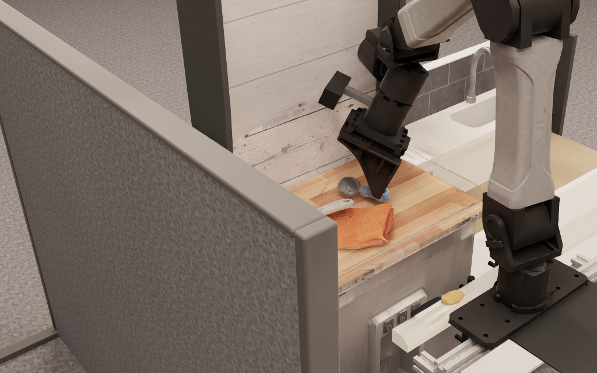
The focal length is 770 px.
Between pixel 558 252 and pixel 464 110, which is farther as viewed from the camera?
pixel 464 110

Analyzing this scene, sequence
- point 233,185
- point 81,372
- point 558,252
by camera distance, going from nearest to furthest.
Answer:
point 233,185 → point 558,252 → point 81,372

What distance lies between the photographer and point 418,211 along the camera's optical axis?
1.200m

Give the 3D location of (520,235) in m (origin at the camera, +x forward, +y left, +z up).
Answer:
(0.919, -0.263, -0.058)

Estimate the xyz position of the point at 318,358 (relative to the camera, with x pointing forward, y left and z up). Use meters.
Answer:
(0.830, -0.021, -0.184)

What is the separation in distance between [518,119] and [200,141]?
1.205 ft

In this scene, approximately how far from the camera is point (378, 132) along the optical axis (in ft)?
3.741

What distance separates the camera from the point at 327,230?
0.755 meters

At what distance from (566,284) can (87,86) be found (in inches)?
27.57

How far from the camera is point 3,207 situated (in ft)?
7.845

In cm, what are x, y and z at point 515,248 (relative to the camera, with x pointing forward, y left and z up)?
(93.3, -26.2, -7.5)

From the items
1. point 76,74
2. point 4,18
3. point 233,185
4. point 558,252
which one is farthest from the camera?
point 4,18

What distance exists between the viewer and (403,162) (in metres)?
1.332

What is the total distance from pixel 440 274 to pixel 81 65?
0.637 metres

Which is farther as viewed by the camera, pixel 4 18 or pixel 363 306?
pixel 4 18

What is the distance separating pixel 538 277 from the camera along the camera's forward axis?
0.940m

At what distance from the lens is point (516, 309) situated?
96.1cm

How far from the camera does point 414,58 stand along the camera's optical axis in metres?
1.092

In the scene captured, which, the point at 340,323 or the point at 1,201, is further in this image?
the point at 1,201

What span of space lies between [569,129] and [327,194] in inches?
67.44

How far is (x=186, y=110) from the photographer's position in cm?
293.7

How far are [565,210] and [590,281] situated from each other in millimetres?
482

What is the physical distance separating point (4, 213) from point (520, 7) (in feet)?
6.354
